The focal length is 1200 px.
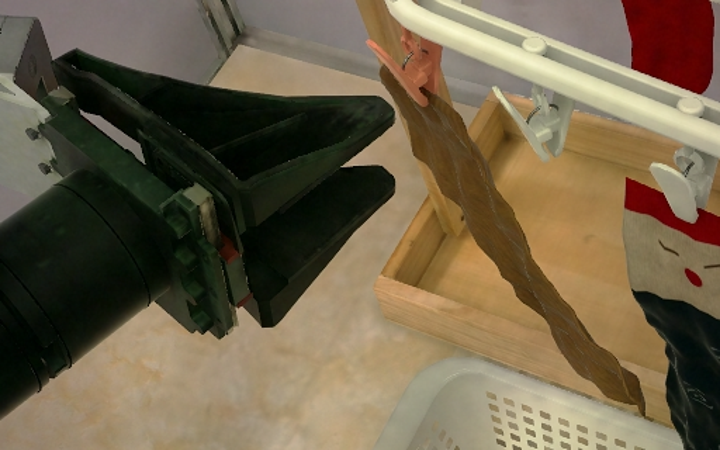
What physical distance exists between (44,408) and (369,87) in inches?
17.45

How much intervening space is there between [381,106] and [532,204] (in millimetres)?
632

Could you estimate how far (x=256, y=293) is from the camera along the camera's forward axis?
0.463 meters

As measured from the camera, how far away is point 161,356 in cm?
107.4

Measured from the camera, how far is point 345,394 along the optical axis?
1.009m

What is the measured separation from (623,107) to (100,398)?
2.340ft

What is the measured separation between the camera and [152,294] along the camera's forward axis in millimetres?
442

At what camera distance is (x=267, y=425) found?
1.008 meters

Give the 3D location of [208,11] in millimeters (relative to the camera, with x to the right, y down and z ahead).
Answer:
(-163, -230, 1293)

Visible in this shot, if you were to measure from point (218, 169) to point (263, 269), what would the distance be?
0.221ft

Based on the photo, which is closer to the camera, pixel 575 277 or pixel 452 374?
pixel 452 374

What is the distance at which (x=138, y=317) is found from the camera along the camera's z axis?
1.106 m

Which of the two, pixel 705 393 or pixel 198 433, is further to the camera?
pixel 198 433

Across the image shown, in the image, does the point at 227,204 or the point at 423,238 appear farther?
the point at 423,238

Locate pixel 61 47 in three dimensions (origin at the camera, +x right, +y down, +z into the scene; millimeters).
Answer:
(-284, -169, 1139)

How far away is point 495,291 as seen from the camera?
1.026m

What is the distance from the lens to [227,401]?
103.1 cm
